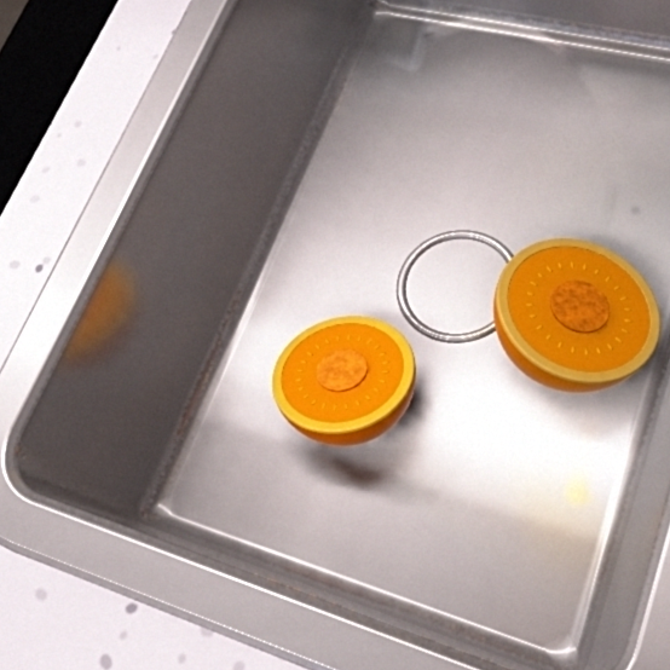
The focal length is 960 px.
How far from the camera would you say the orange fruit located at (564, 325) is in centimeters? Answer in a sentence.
The camera is 26.4 cm from the orange fruit located at (564, 325).
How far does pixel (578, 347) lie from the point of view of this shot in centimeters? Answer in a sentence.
I'd say 26.1 cm.
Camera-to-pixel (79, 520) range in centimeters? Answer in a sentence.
It's roughly 22.4 cm from the lens.
